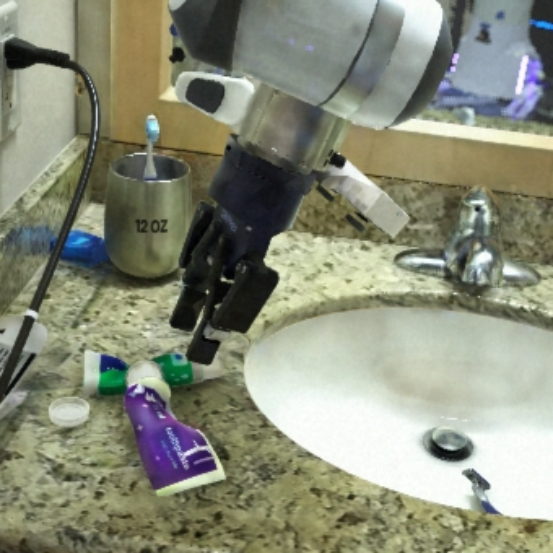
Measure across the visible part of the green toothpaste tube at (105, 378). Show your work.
True size ≈ 3.3 cm
Edge pixels: (105, 395), (107, 356)
Size in pixels = √((107 - 105)² + (395 - 356)²) = 39 px
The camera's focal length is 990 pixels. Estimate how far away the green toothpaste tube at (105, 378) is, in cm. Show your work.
Distance = focal length · true size / size in pixels = 990 · 3.3 / 39 = 83.8 cm
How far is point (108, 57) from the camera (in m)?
1.089
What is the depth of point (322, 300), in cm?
100.0
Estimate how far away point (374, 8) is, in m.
0.602
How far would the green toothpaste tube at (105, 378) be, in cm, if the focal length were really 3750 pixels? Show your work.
Distance = focal length · true size / size in pixels = 3750 · 3.3 / 39 = 317.3 cm
